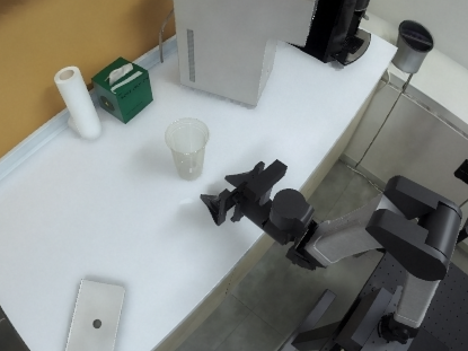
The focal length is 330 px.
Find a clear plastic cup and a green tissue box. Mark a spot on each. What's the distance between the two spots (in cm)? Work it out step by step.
Clear plastic cup: pixel (192, 154), depth: about 68.2 cm
Green tissue box: pixel (140, 93), depth: about 88.2 cm
Difference in the image plane: about 21.5 cm
Depth difference = 88.2 - 68.2 = 20.0 cm
Total distance = sqrt(difference in the image plane^2 + depth difference^2) = sqrt(21.5^2 + 20.0^2) = 29.4 cm
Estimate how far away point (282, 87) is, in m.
0.97
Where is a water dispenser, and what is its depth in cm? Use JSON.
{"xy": [220, 54], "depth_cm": 81.1}
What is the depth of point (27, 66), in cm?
72.3
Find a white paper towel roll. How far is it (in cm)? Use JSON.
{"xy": [79, 121], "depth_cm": 81.1}
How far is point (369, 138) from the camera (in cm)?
150.6
